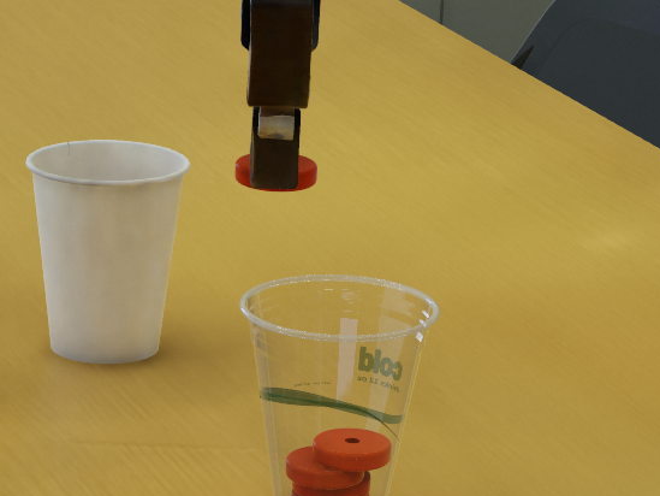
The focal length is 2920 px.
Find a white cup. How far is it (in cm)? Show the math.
Location: (106, 278)
Opposite edges: (108, 139), (108, 363)
Size in the image = 363 - 139 = 224 px
True size ≈ 13.1 cm
Distance from the camera = focal length × true size / size in the image = 2920 × 13.1 / 224 = 170.8 cm
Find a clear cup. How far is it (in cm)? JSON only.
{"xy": [315, 423], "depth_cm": 136.1}
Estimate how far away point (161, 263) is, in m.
1.614
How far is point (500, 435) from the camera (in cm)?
154.0
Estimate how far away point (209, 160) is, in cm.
205.0
